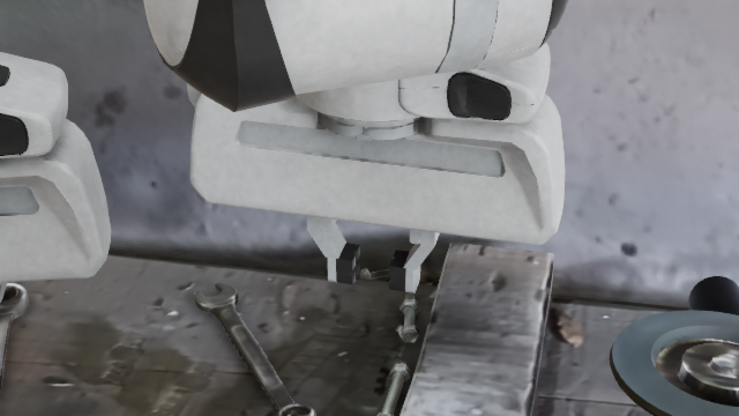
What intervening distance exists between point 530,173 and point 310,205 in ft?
0.401

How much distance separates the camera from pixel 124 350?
0.841 meters

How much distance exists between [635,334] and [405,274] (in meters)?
0.136

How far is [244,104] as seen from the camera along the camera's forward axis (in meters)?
0.557

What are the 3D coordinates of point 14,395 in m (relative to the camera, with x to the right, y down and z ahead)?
(-0.206, 0.109, 0.803)

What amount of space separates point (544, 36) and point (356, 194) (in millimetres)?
181

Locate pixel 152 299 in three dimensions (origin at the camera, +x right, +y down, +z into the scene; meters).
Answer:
(-0.140, 0.059, 0.890)

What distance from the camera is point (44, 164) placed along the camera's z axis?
0.651m

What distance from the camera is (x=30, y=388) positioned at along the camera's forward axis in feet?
2.652

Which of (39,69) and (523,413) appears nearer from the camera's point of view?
(39,69)

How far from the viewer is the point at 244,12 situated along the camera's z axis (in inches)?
20.38

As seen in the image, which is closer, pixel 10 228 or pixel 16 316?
pixel 10 228

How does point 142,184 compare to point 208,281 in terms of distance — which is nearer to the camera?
point 208,281

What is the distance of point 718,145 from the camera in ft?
2.818

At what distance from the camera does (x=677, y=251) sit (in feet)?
2.956

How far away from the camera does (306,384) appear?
0.808 metres

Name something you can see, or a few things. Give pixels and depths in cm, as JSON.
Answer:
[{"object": "silver bolt", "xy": [410, 312], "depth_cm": 85.7}, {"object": "small wrench", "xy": [224, 312], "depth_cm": 86.7}]

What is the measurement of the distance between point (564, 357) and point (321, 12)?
0.364m
